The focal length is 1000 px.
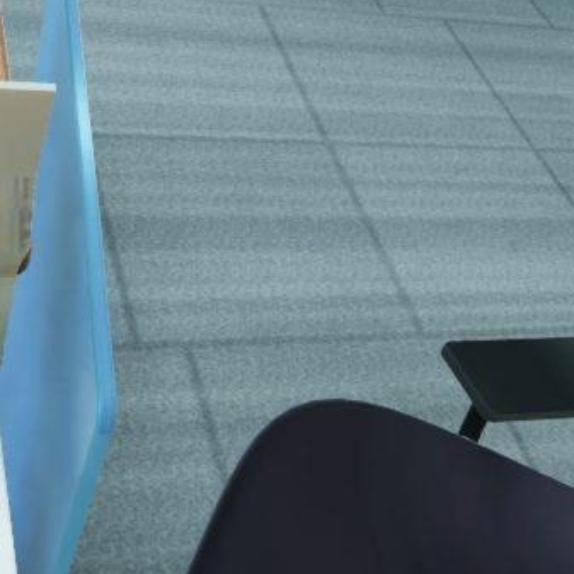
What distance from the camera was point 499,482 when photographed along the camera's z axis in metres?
0.960

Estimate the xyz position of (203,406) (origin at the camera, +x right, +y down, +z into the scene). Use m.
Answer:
(-0.123, 0.175, 1.474)

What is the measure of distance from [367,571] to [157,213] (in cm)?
99.2

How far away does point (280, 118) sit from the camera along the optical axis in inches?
79.95

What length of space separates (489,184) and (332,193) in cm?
36.9

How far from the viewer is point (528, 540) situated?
3.032 ft

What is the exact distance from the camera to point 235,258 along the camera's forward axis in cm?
171.0

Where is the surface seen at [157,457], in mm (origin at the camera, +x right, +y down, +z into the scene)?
(-180, 236, 1390)

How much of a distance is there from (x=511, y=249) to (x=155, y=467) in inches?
35.34

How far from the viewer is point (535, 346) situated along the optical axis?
833mm

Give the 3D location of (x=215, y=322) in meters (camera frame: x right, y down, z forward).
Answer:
(-0.115, 0.057, 1.594)

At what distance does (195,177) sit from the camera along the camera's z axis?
1.823 m

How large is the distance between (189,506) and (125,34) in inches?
44.09

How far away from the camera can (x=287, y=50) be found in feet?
7.277

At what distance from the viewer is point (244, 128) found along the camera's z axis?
1971 mm

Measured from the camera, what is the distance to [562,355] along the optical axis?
83.6 centimetres
